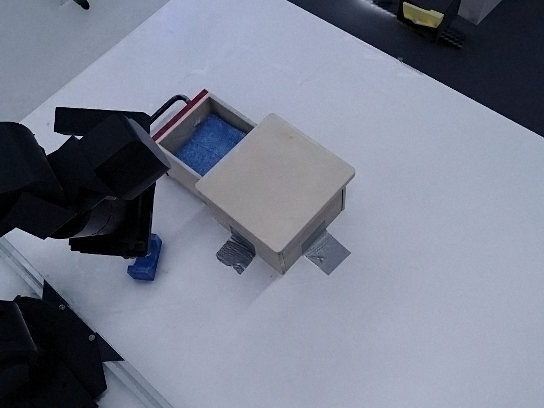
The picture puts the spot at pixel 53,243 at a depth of 802 millimetres.
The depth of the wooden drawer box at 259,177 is 697 millimetres.
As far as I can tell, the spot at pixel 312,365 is 688 millimetres from the camera.
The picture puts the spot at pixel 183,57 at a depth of 941 millimetres.
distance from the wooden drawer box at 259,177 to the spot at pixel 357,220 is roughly 166 millimetres
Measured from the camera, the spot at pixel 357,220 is 772 millimetres away.
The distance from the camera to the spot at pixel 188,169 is 733 millimetres.
